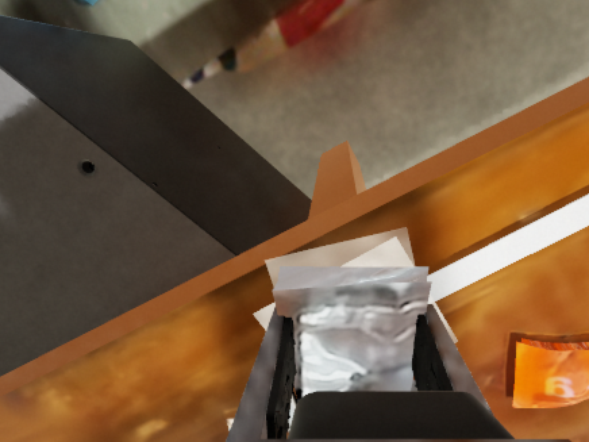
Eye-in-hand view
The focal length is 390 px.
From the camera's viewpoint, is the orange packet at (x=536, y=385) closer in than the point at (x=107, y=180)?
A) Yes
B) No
A) Yes
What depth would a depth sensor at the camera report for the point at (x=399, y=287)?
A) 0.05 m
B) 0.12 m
B) 0.12 m
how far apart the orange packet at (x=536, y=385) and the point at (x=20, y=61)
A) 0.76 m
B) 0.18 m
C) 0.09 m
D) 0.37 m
D) 0.37 m
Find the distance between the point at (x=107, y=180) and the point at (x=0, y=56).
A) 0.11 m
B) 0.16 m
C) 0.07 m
A) 0.11 m
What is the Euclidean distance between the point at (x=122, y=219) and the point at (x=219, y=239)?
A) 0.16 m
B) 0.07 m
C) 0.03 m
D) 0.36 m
B) 0.07 m
